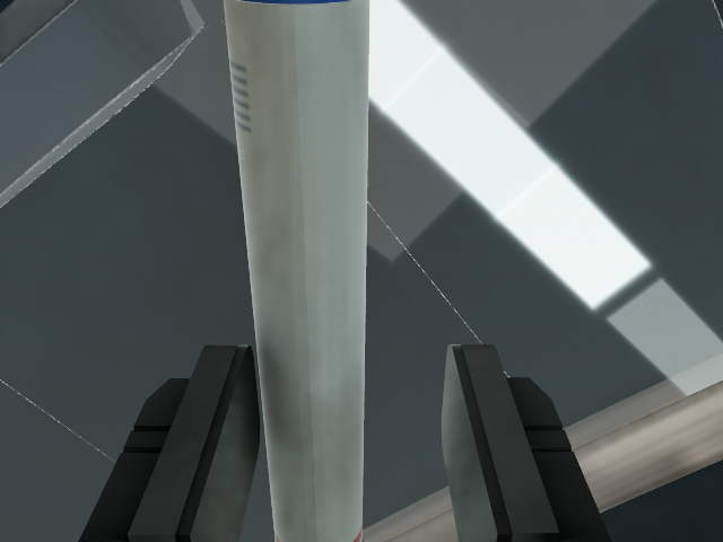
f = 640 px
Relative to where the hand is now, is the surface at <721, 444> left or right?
right
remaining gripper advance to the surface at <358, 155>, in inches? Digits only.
0.2
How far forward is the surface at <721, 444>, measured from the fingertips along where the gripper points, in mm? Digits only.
25
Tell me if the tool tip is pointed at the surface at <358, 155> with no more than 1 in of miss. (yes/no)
no
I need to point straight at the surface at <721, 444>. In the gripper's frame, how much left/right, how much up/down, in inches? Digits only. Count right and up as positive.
[3.1, -1.2]
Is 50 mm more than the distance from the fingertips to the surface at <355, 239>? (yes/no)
yes
